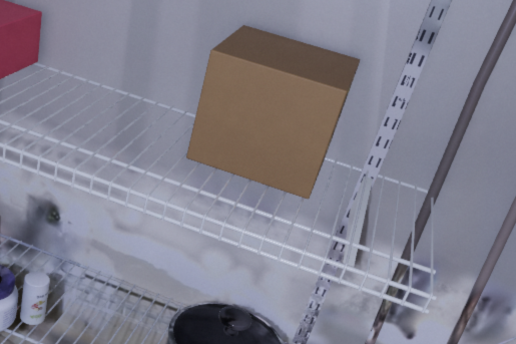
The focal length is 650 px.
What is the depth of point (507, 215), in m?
0.962
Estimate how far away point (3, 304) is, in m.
1.070
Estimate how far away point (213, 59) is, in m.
0.839
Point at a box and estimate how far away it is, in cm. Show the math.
Pixel: (268, 75)
Edge pixels: (202, 85), (334, 129)
Span in pixels = √((334 − 202)² + (129 − 85)²) = 139 px
Physical span ≈ 18.1 cm
Depth = focal length × physical span / span in pixels = 650 × 18.1 / 139 = 84.6 cm
